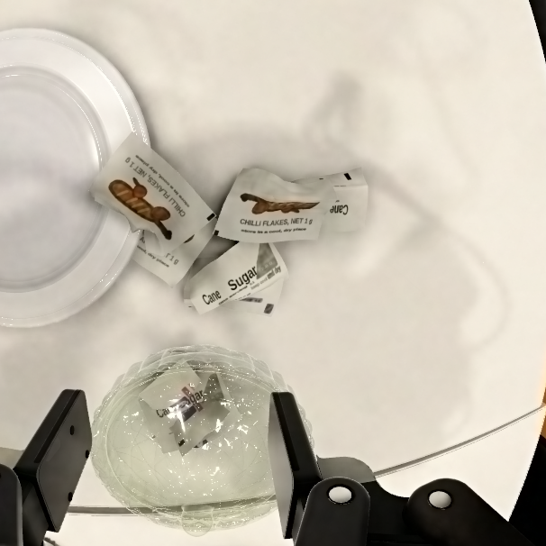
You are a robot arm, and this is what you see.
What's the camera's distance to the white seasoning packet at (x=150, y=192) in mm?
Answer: ~194 mm.
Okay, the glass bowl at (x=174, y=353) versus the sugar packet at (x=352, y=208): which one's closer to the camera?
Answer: The glass bowl.
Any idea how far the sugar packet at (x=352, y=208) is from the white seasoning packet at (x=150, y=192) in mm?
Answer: ~115 mm.
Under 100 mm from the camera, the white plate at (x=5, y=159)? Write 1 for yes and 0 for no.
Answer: 0
